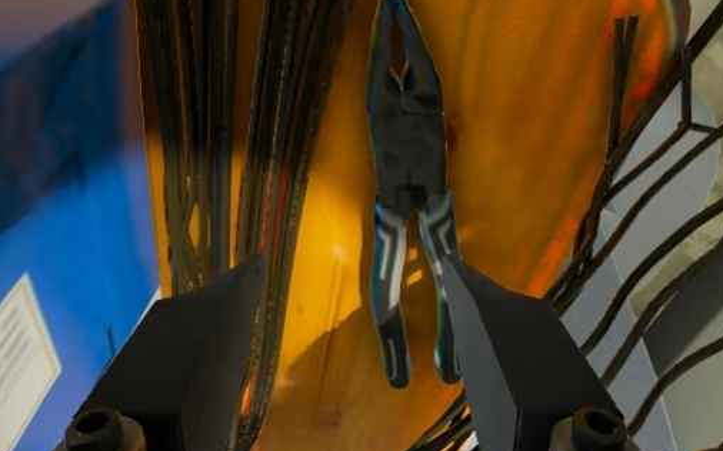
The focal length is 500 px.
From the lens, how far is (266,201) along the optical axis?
0.24 meters

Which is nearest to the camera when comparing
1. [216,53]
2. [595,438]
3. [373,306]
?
[595,438]

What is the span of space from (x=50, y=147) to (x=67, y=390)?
4.27 inches

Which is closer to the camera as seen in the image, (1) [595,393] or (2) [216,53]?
(1) [595,393]

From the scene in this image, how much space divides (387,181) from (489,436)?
0.15 metres

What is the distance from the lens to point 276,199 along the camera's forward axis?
0.770ft

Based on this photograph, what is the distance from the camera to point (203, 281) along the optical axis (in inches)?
10.77

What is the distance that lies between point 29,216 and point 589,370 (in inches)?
6.15

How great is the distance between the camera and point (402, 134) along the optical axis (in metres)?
0.20

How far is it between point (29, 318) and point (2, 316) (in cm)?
1.7

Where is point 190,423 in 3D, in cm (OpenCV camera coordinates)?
(-2.2, 2.4, 6.7)

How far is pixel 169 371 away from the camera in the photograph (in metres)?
0.07

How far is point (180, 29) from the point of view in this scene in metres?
0.18

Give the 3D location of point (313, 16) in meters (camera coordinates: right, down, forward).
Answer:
(-0.018, -0.078, 0.178)

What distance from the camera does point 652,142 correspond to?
70.7cm

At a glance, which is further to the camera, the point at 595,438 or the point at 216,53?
the point at 216,53

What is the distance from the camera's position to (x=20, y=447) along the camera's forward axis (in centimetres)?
18.6

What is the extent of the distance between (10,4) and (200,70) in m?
0.06

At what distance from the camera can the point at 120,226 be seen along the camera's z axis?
218mm

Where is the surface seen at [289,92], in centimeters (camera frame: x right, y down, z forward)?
(-2.9, -5.5, 19.8)

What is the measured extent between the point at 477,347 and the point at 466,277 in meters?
0.02

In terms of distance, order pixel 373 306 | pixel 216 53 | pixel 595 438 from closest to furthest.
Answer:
pixel 595 438
pixel 216 53
pixel 373 306

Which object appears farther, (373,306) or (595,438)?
(373,306)
